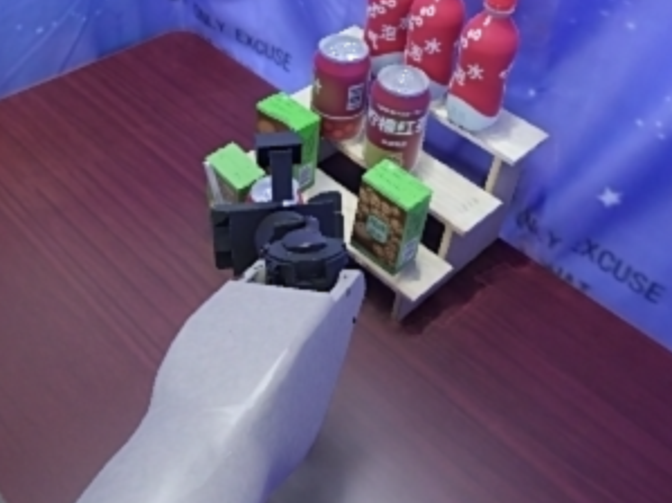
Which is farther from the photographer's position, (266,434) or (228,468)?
(266,434)

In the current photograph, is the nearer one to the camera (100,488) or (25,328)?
(100,488)

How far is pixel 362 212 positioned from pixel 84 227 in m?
0.352

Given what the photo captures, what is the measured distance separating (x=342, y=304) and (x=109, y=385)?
0.315m

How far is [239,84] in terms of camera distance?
107.8cm

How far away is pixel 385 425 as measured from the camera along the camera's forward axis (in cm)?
71.4

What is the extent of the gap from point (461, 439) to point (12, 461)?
16.59 inches

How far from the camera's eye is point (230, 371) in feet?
1.483

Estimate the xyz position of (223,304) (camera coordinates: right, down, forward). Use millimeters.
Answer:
(-81, 36, 509)

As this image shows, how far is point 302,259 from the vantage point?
541 millimetres

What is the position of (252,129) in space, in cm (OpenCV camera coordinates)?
(-12.1, -18.0, 100.7)

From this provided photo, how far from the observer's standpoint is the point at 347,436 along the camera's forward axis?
0.703 meters

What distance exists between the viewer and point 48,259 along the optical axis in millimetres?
818

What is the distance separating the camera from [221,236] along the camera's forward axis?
0.696 metres

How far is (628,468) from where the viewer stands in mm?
706

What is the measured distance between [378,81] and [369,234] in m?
0.163

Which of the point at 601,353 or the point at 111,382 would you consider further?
the point at 601,353
